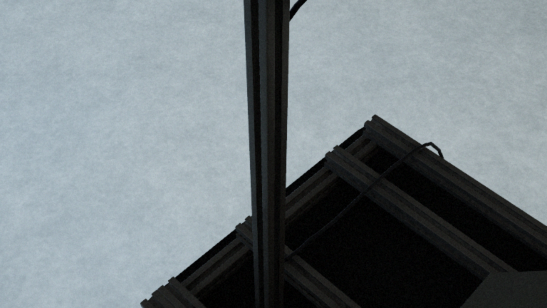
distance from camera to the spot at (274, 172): 21.0 in.
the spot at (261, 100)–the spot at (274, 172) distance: 3.4 in.
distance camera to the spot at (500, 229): 29.6 in.
